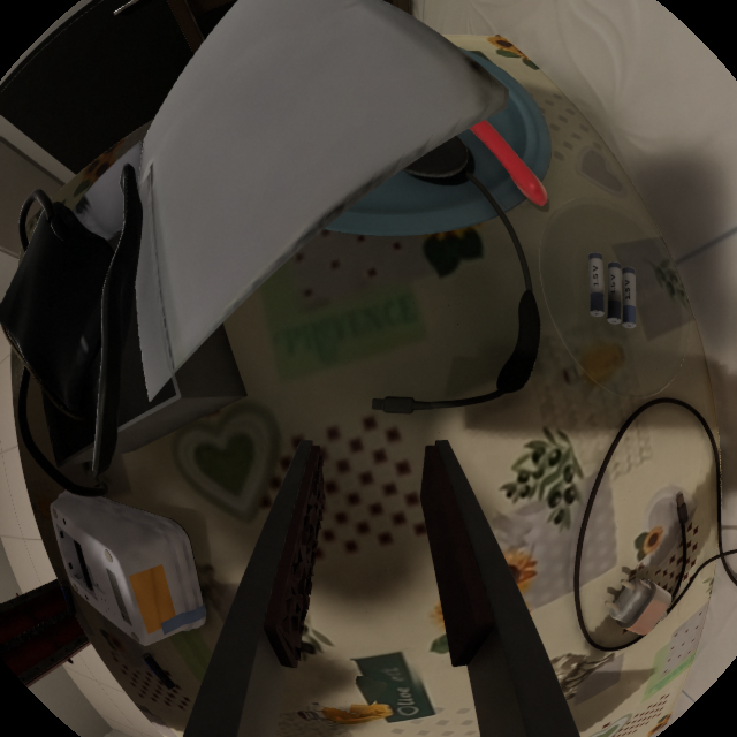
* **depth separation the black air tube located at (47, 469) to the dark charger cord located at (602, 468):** 0.06m.
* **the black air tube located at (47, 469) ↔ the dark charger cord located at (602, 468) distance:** 0.32m.
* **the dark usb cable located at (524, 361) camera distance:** 0.16m.
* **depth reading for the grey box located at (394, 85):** 0.04m.
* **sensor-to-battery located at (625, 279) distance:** 0.17m.
